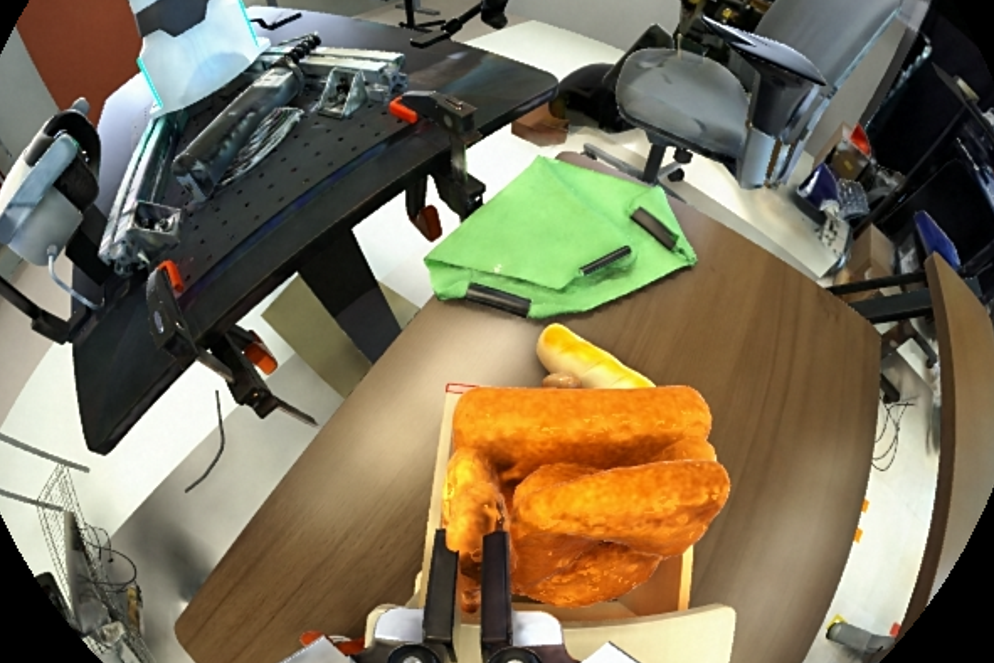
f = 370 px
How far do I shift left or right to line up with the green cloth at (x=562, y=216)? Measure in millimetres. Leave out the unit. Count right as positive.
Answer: 69
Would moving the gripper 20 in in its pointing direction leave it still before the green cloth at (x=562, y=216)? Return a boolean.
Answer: false
